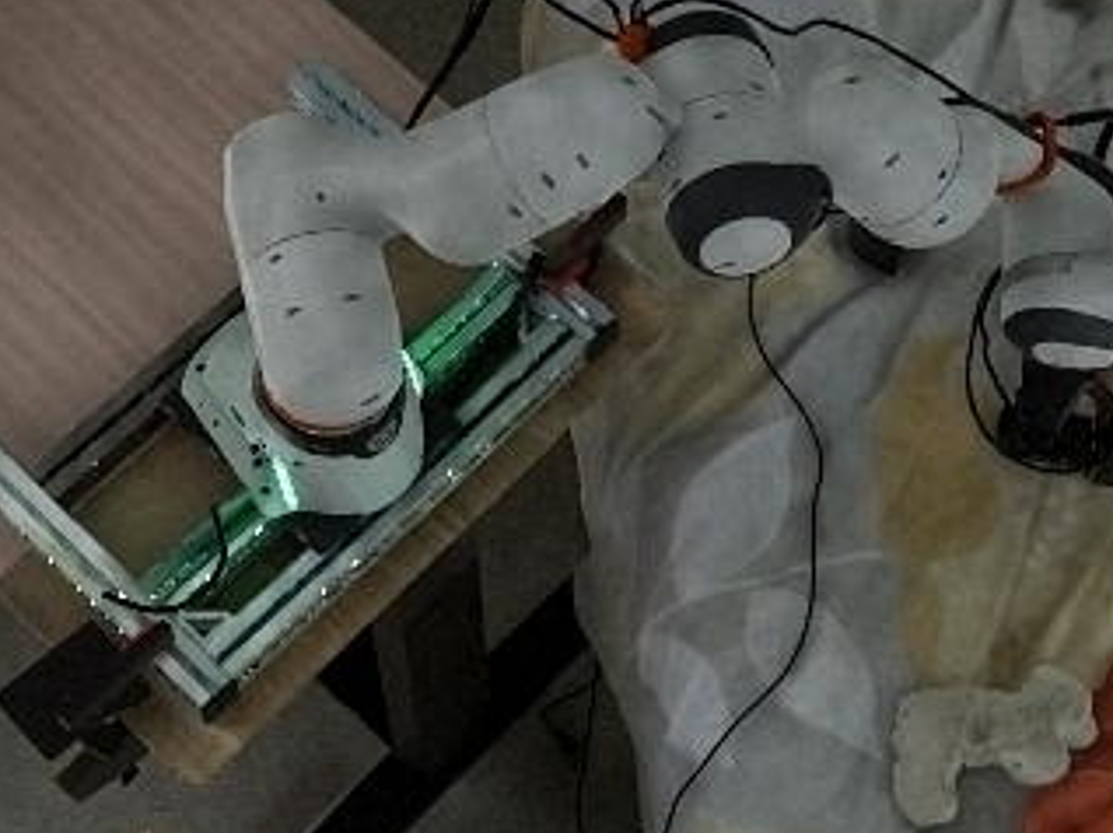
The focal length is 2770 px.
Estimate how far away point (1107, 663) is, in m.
2.467
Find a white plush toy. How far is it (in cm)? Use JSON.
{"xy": [978, 736], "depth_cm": 235.9}
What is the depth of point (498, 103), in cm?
201.9
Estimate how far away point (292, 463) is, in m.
2.322
